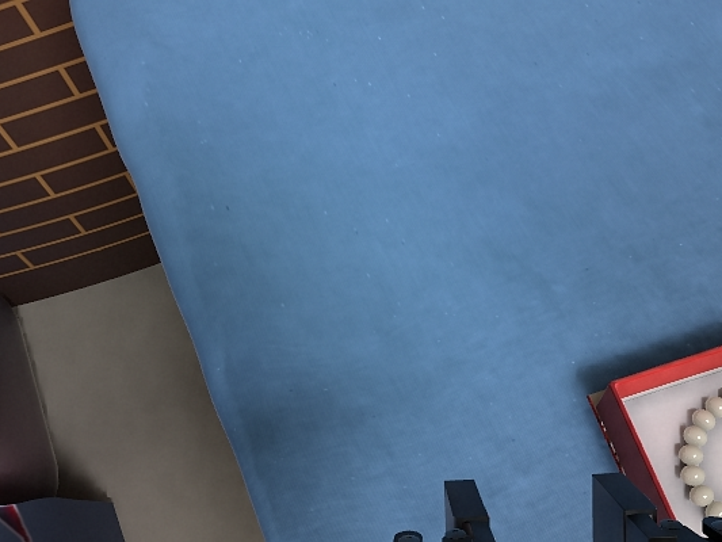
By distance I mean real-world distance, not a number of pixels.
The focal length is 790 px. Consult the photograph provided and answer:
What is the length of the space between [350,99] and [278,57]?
5.3cm

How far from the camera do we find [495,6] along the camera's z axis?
487 millimetres

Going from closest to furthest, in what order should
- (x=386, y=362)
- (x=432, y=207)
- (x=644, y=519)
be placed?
(x=644, y=519) → (x=386, y=362) → (x=432, y=207)

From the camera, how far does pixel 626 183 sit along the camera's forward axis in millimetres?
432

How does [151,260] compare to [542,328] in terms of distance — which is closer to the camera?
[542,328]

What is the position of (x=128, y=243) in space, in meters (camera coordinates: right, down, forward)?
(-0.352, -0.042, 1.180)

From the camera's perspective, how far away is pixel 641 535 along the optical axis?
16.4 centimetres

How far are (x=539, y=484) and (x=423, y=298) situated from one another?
107mm

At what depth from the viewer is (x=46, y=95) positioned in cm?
88.6

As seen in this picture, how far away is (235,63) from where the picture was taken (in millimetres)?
473

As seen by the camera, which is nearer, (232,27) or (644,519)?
(644,519)

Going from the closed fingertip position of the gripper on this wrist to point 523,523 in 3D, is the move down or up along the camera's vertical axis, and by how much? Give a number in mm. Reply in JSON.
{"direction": "down", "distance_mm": 56}

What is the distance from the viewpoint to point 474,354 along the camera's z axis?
0.394m

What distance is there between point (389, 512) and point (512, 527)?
0.056 m

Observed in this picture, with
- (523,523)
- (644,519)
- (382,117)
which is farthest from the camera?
(382,117)

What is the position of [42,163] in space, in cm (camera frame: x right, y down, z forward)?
(-39.8, -13.5, 97.2)

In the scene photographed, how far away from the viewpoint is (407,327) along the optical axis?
403mm

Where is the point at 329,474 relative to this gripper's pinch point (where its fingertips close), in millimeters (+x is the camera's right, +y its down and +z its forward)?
(-57, 39, 185)

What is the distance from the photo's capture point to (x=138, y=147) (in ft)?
1.496

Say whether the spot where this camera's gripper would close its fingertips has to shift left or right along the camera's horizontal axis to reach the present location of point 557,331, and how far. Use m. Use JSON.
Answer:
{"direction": "right", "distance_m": 0.056}

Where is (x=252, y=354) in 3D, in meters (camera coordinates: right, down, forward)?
(-0.056, 0.043, 0.401)

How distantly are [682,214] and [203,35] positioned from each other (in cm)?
29.6

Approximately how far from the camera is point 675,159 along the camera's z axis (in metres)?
0.434

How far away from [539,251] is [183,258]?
19.1 cm

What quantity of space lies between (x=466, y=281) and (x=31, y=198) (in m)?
0.787

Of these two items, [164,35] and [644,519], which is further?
[164,35]

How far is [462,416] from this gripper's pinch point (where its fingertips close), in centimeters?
19.2
